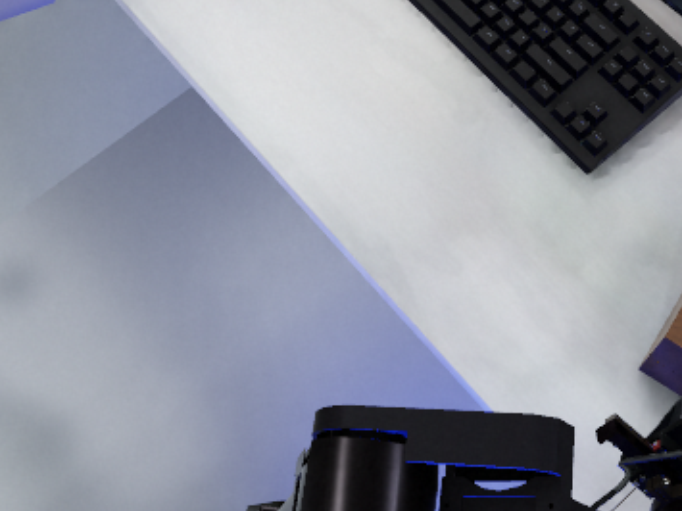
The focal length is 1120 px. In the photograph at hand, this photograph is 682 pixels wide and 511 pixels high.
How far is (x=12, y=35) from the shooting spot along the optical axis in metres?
1.894

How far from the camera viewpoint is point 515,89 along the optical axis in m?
0.972

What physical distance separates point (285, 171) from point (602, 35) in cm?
30.2

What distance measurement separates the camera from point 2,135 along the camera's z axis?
1832mm

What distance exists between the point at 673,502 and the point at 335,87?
0.456 meters

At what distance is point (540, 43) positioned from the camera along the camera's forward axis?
97.5 cm

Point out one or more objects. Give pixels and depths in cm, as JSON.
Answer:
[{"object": "keyboard", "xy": [529, 25], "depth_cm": 97.7}]

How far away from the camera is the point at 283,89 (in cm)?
99.8

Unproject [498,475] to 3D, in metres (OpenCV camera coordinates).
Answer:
(0.068, 0.093, 0.492)

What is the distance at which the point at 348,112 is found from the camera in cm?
98.8

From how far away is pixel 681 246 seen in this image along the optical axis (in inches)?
36.75

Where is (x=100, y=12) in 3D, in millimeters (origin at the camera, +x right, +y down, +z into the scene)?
(-409, -415, 1903)

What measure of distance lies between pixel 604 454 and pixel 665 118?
0.985ft

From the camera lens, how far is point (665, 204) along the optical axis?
947mm
